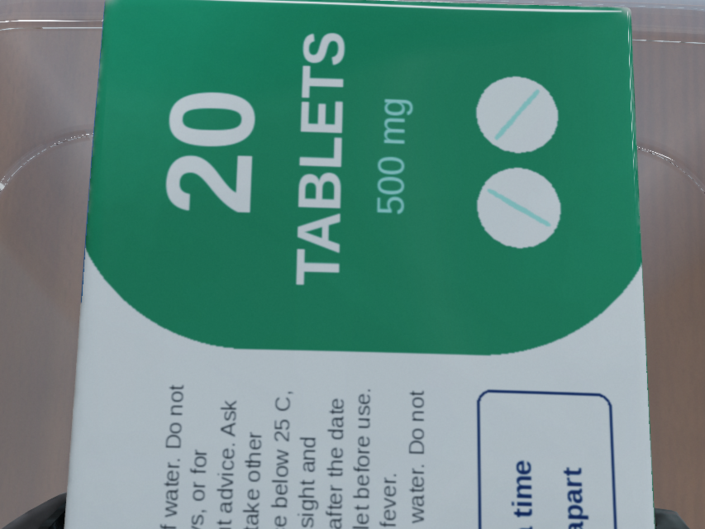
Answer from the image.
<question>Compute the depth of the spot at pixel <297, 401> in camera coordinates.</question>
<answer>0.084m</answer>
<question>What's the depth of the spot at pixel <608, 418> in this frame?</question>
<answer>0.084m</answer>
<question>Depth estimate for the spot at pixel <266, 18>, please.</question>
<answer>0.094m</answer>
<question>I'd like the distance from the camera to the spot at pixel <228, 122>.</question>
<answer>0.091m</answer>
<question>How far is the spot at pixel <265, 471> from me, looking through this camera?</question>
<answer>0.083m</answer>
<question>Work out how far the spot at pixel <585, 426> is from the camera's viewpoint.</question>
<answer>0.083m</answer>
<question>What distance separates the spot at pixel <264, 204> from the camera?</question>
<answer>0.089m</answer>
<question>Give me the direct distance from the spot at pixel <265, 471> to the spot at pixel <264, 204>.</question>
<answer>0.023m</answer>
